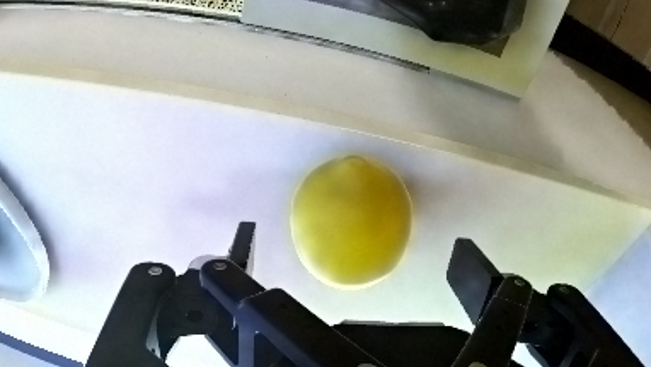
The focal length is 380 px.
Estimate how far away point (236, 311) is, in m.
0.092
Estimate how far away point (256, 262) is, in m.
0.281
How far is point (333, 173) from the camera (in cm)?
17.7
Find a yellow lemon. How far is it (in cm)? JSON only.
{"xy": [334, 236], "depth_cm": 16.9}
